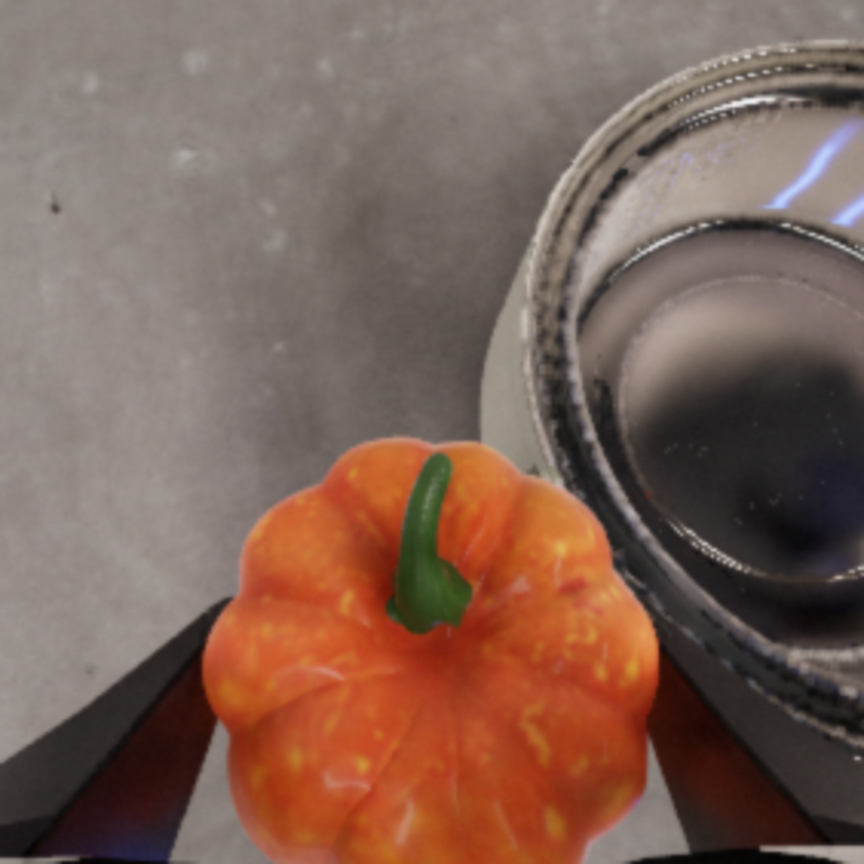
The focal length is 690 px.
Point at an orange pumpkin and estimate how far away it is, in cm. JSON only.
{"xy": [387, 657], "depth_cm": 10.7}
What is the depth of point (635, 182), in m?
0.25
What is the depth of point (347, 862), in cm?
9.8
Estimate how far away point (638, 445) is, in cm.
28.8
